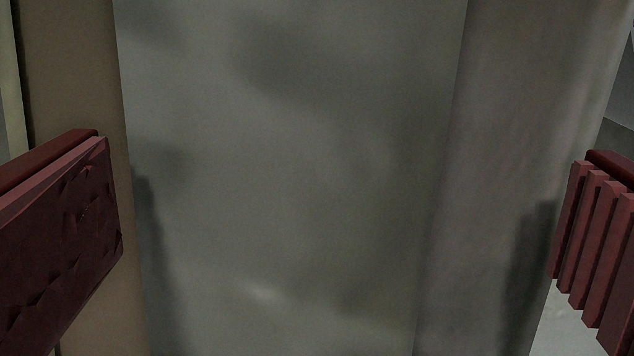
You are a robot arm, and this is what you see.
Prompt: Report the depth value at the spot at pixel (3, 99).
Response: 8.1 centimetres.

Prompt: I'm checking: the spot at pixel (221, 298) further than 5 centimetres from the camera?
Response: Yes.

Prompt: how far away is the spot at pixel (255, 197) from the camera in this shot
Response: 8.7 centimetres.

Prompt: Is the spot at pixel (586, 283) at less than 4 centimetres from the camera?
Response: No.

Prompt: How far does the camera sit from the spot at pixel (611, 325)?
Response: 6.1 centimetres.

